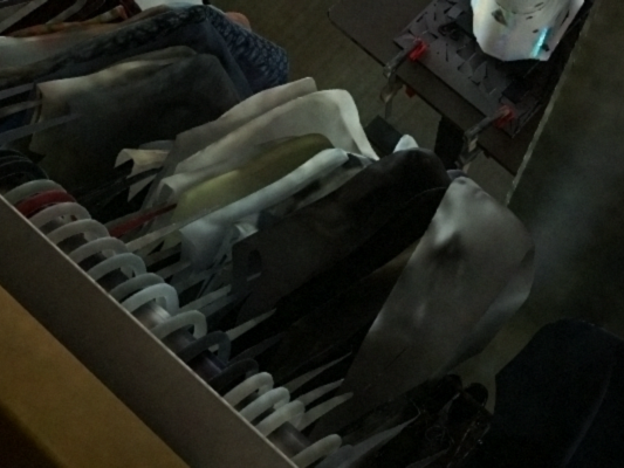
Q: The surface at column 500, row 191 vs the navy patterned shirt near column 253, row 60: is the first one farther from the camera? Yes or no?
A: yes
Q: How far into the scene is the grey jacket near column 481, row 260, counting from the camera? Give it in millimetres. Tell me briefly.
A: 567 mm, roughly.
Q: In this photo, does the surface at column 456, row 12 lie less than 1000 mm from the point the shot was taken from? Yes or no?
A: no
Q: Which has more distance from the camera: the surface at column 424, row 369 or the surface at column 413, row 70? Tell me briefly.
A: The farther one is the surface at column 413, row 70.
Q: the depth at the surface at column 472, row 23? Give it in millimetres. Tell me briefly.
A: About 1544 mm from the camera.
Q: what is distance of the surface at column 75, row 123 to the camera
Give it in millimetres. Tell me briefly.
A: Depth: 665 mm.
